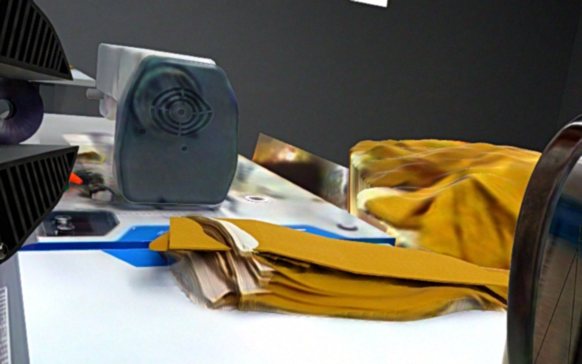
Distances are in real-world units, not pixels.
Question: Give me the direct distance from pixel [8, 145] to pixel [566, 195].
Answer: 17.0 centimeters

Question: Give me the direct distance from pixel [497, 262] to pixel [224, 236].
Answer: 41.3 centimeters

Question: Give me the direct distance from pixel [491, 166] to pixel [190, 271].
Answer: 70.2 centimeters

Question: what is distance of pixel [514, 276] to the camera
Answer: 17.1 centimeters

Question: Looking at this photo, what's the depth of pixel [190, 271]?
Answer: 61.5 centimeters

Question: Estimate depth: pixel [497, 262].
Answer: 83.4 centimeters

